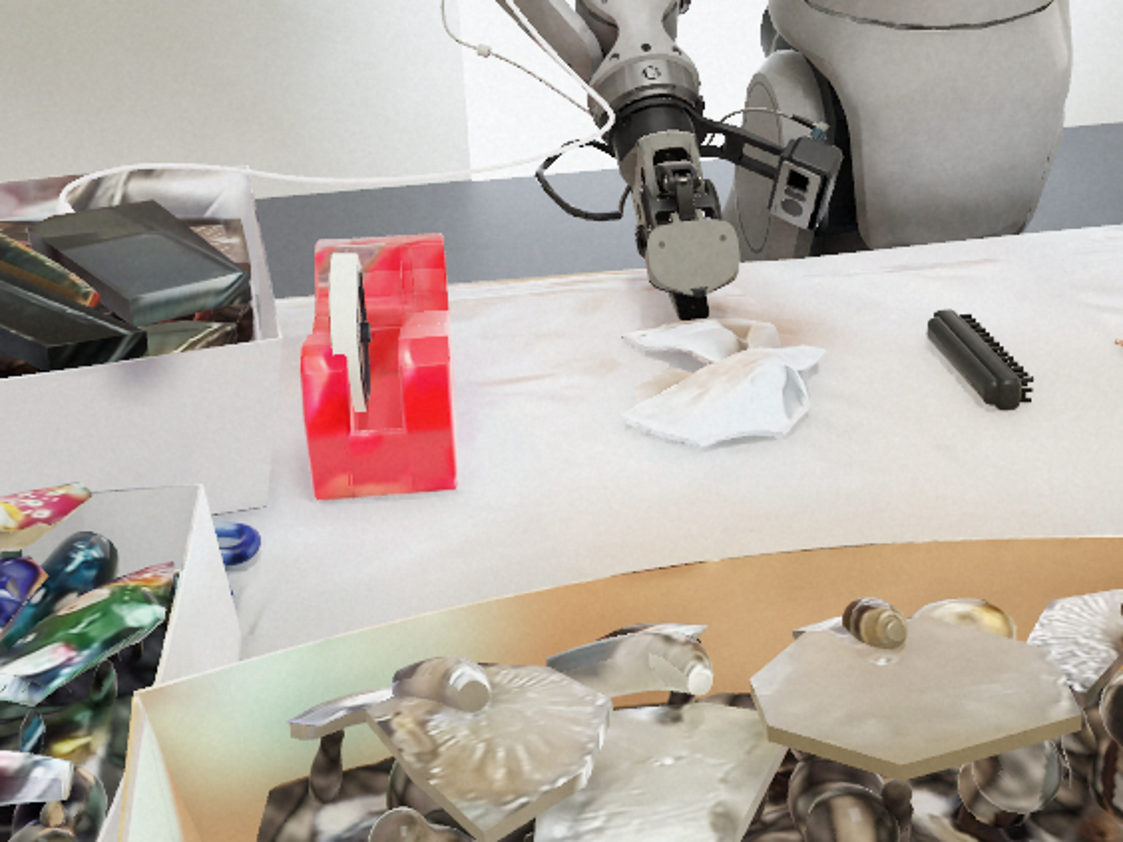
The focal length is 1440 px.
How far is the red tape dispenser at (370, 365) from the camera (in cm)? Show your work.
True size ≈ 7.9 cm
Edge pixels: (300, 371), (453, 360)
Size in the image = √((453 − 300)² + (371 − 360)²) = 153 px
Depth = focal length × true size ÷ size in the image = 1440 × 7.9 ÷ 153 = 74.4 cm
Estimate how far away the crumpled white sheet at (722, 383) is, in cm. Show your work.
True size ≈ 9.7 cm
Edge pixels: (643, 383), (806, 383)
Size in the image = 806 − 643 = 163 px
Depth = focal length × true size ÷ size in the image = 1440 × 9.7 ÷ 163 = 85.7 cm
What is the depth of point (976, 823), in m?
0.47
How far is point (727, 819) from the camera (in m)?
0.43
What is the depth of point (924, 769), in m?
0.40
